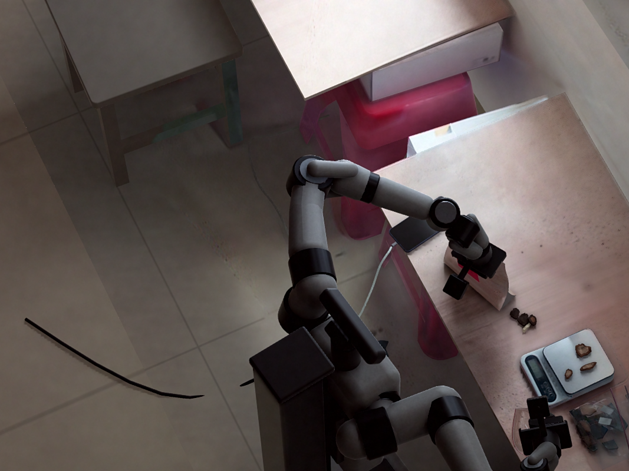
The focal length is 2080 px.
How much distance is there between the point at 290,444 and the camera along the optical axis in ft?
13.536

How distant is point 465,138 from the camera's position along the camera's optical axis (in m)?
4.932

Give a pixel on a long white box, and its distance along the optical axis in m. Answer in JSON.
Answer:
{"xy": [450, 59], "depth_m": 5.109}

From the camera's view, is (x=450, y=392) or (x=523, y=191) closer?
(x=450, y=392)

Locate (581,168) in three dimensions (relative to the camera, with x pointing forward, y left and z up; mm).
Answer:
(4883, -626, 157)

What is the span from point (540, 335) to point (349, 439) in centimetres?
79.1

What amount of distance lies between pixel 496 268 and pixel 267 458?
0.623 metres

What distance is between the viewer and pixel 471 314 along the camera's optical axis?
470.1 cm

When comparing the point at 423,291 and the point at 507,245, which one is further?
the point at 423,291

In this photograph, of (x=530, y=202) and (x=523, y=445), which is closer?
(x=523, y=445)

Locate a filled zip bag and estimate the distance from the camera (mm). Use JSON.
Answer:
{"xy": [603, 436], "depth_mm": 4513}

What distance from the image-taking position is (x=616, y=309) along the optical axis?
4698 millimetres

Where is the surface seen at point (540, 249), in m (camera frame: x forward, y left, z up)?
(4.779, -0.519, -0.033)

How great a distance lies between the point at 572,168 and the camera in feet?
16.025

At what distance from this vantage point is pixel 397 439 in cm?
404.8

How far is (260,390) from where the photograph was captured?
4030 mm

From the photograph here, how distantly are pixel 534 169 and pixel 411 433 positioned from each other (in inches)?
41.25

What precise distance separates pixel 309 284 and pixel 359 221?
1372 millimetres

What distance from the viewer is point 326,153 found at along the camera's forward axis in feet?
17.965

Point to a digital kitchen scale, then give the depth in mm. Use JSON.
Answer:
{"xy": [556, 358], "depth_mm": 4608}
